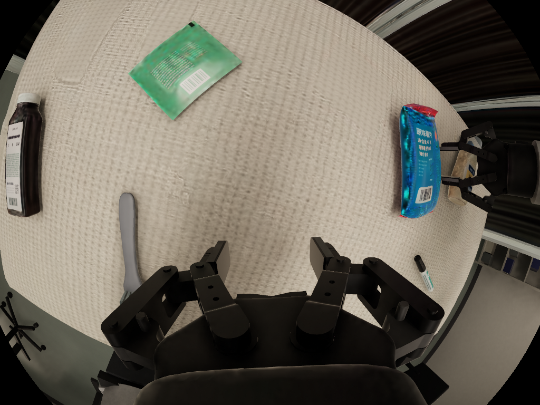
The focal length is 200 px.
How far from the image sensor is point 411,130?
209 mm

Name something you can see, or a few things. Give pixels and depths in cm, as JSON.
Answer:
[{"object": "green flat packet", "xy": [196, 71], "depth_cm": 17.2}, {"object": "brown bottle", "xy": [38, 204], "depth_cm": 14.2}, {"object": "blue bag", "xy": [425, 165], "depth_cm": 21.6}]

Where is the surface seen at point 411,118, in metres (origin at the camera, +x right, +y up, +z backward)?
(0.182, 0.109, -0.204)

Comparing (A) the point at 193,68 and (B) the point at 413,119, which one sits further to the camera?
(B) the point at 413,119

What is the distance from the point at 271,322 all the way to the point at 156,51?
0.869ft

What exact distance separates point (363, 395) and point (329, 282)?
0.209ft

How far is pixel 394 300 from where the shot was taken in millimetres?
72

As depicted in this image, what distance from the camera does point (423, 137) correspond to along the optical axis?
0.687 feet

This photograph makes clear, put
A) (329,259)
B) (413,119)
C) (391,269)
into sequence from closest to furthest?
1. (391,269)
2. (329,259)
3. (413,119)

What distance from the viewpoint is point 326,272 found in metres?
0.087

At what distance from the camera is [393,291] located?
73 millimetres

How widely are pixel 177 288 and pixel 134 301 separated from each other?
0.098 ft

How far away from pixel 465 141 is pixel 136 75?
0.448 meters

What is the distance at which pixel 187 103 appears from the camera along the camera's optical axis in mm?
179

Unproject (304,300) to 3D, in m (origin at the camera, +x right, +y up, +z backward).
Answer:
(0.014, -0.040, -0.077)

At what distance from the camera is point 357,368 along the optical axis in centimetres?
2.4

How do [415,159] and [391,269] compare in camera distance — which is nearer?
[391,269]

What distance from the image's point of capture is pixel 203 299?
0.229 ft
